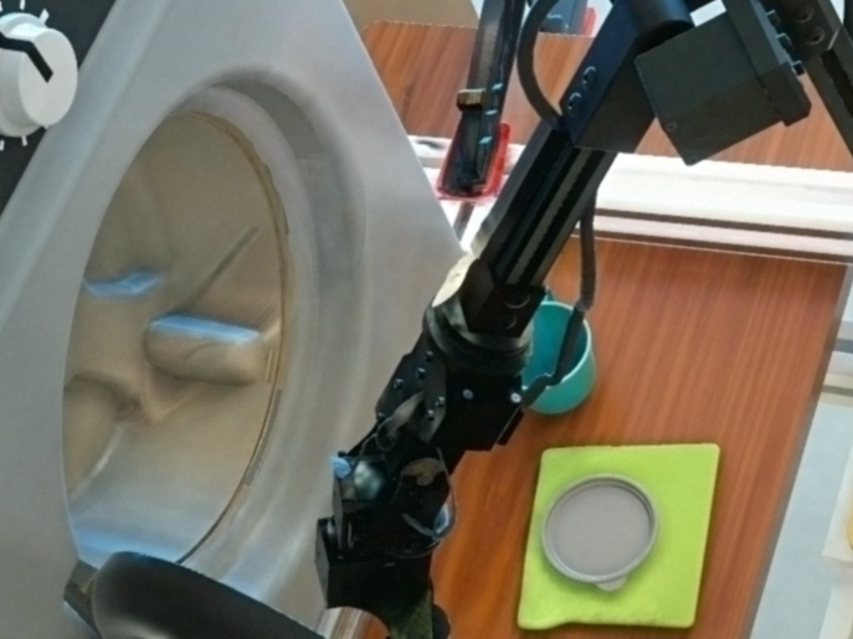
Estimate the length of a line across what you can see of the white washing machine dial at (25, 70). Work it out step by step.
True size: about 5.0 cm
Endpoints: (25, 13), (25, 136)
Apparent size = 136 - 13 = 123 px
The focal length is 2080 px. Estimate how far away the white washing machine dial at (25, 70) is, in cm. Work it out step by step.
Depth = focal length * true size / apparent size = 2080 * 5.0 / 123 = 84.6 cm
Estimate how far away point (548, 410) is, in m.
1.17
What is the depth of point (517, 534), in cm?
114.6
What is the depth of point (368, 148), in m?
1.10
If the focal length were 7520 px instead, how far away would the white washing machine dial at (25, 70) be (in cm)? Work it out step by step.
Depth = focal length * true size / apparent size = 7520 * 5.0 / 123 = 305.7 cm
